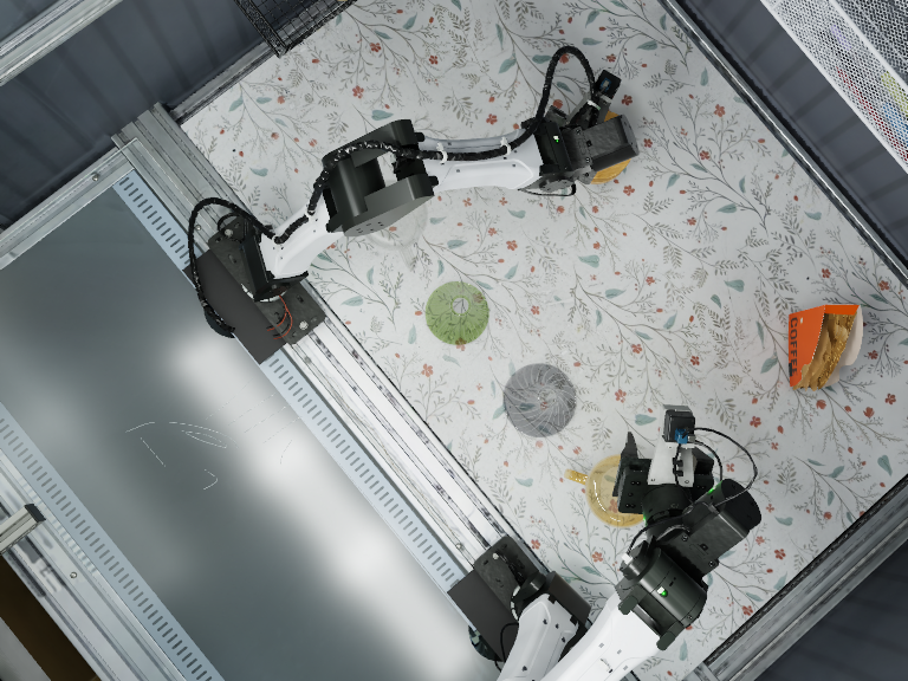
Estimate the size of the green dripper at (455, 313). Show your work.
True size ≈ 9.4 cm
Edges: (425, 313), (489, 313)
Size in the image = 489 - 425 = 64 px
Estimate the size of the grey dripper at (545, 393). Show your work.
True size ≈ 10.9 cm
Edges: (513, 426), (565, 374)
Size in the image = √((565 - 513)² + (426 - 374)²) = 74 px
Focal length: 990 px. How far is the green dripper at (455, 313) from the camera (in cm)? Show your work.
Distance from the camera = focal length · true size / size in the image = 990 · 9.4 / 64 = 145.4 cm
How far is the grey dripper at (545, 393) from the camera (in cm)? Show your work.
Distance from the camera = focal length · true size / size in the image = 990 · 10.9 / 74 = 145.8 cm
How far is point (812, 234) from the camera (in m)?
1.520
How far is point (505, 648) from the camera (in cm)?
141.7
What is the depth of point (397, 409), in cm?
146.4
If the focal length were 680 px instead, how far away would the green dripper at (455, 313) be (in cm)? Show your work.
Distance from the camera = focal length · true size / size in the image = 680 · 9.4 / 64 = 99.9 cm
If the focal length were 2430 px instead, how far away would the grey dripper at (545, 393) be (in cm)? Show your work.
Distance from the camera = focal length · true size / size in the image = 2430 · 10.9 / 74 = 357.9 cm
